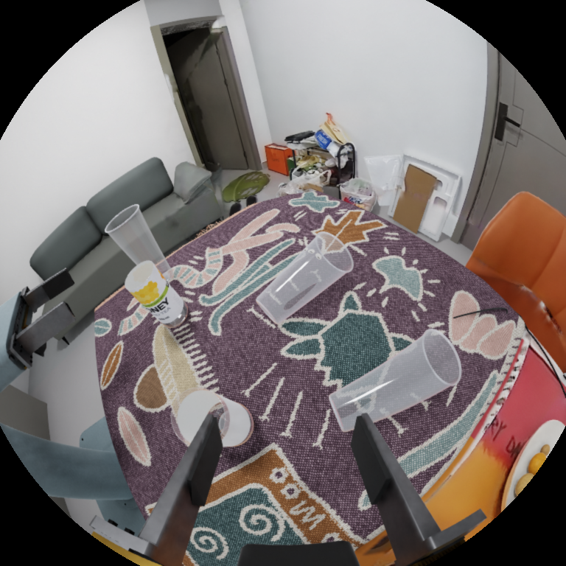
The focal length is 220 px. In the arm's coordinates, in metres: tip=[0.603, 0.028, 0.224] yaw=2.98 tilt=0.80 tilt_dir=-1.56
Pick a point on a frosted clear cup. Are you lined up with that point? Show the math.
Frosted clear cup: at (365, 394)
Going straight down, the gripper lands at: (304, 434)
Gap right in the picture: about 0.067 m
Gap up in the picture: about 0.035 m
Picture right, in the arm's axes = (cos(yaw), sin(yaw)) = (cos(2.98), sin(2.98)) = (-0.987, 0.161)
Picture up, in the arm's axes = (-sin(yaw), cos(yaw)) = (-0.161, -0.987)
Move = gap right * picture right + gap up * picture up = 0.067 * (-0.987, 0.161) + 0.035 * (-0.161, -0.987) = (-0.072, -0.024) m
Goal = tip + move = (0.603, 0.028) + (-0.072, -0.024) = (0.531, 0.004) m
Distance to move = sqrt((-0.072)^2 + (-0.024)^2) = 0.076 m
Lined up (within 0.02 m)? 0.076 >= 0.02, so no
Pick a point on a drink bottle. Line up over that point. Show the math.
Drink bottle: at (141, 279)
Going straight down, the gripper lands at: (304, 434)
Gap right in the picture: about -0.249 m
Gap up in the picture: about 0.201 m
Picture right, in the arm's axes = (cos(yaw), sin(yaw)) = (cos(2.98), sin(2.98)) = (-0.987, 0.161)
Picture up, in the arm's axes = (-sin(yaw), cos(yaw)) = (-0.161, -0.987)
Move = gap right * picture right + gap up * picture up = -0.249 * (-0.987, 0.161) + 0.201 * (-0.161, -0.987) = (0.213, -0.238) m
Goal = tip + move = (0.603, 0.028) + (0.213, -0.238) = (0.816, -0.210) m
Distance to move = sqrt(0.213^2 + (-0.238)^2) = 0.319 m
Already lined up (within 0.02 m)? 0.319 >= 0.02, so no
